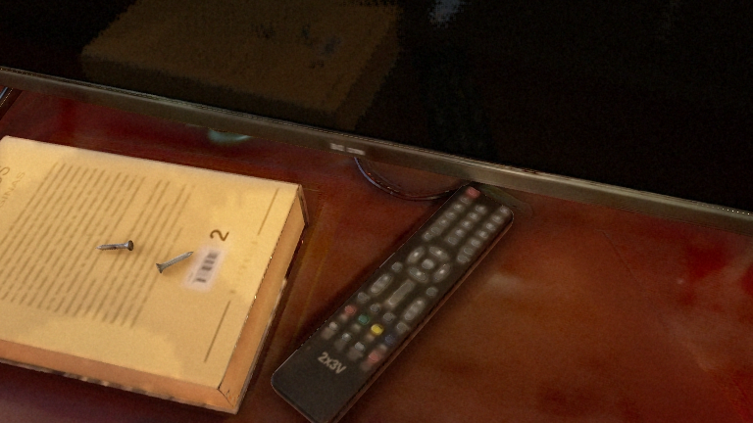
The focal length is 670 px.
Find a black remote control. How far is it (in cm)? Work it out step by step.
Position in the image: (368, 321)
Endpoints: (368, 277), (421, 328)
Apparent span = sqrt((421 - 368)^2 + (328 - 277)^2) = 74 px
True span: about 5.0 cm
Depth = focal length * true span / apparent span = 670 * 5.0 / 74 = 45.3 cm
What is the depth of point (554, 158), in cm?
43.2
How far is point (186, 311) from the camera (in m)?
0.415
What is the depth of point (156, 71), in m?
0.485
